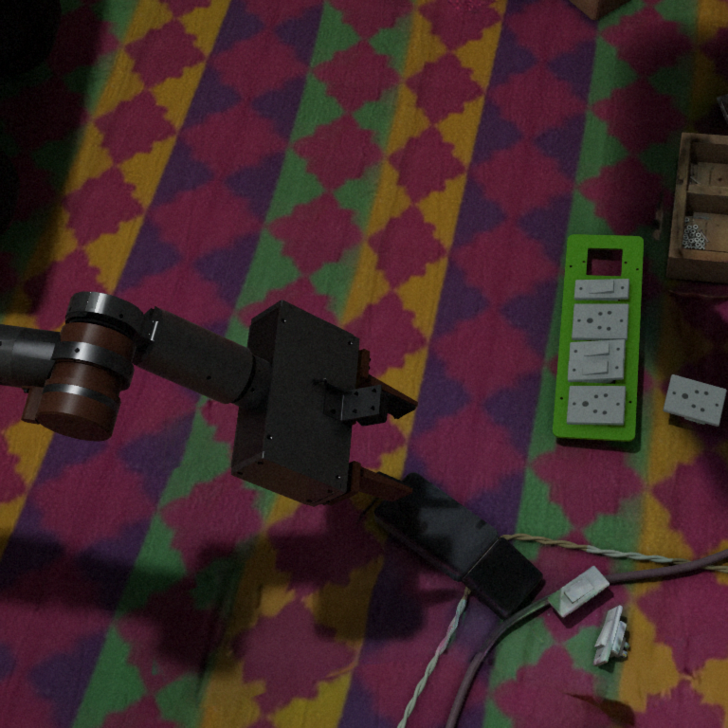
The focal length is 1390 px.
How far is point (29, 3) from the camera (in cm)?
154.5
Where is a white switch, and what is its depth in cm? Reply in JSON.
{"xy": [573, 591], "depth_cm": 127.7}
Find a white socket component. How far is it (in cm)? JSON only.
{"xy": [692, 394], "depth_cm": 137.7}
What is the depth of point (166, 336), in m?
1.03
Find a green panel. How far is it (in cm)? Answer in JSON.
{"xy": [593, 335], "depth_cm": 141.6}
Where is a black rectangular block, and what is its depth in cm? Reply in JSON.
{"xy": [494, 579], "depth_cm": 129.0}
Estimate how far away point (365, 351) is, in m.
1.17
